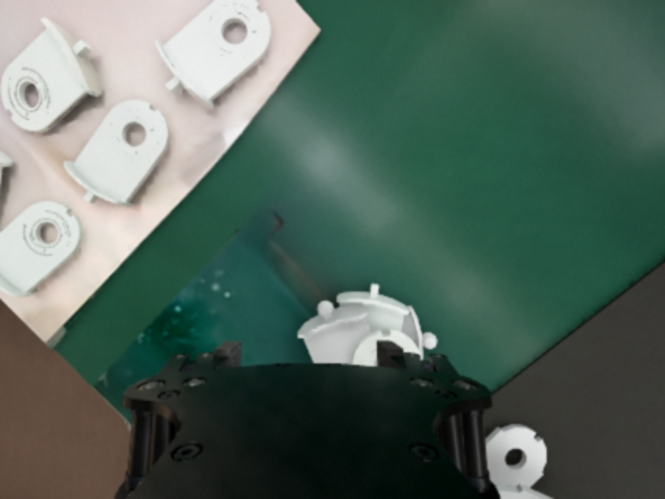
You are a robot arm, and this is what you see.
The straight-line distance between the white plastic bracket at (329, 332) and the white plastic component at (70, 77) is 29.3 cm.
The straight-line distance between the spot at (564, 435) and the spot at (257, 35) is 42.5 cm.
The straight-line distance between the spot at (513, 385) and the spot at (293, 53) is 33.6 cm.
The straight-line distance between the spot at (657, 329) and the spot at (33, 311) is 55.3 cm.
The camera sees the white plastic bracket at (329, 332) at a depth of 20.7 cm.
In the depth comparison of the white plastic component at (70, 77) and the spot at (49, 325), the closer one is the white plastic component at (70, 77).
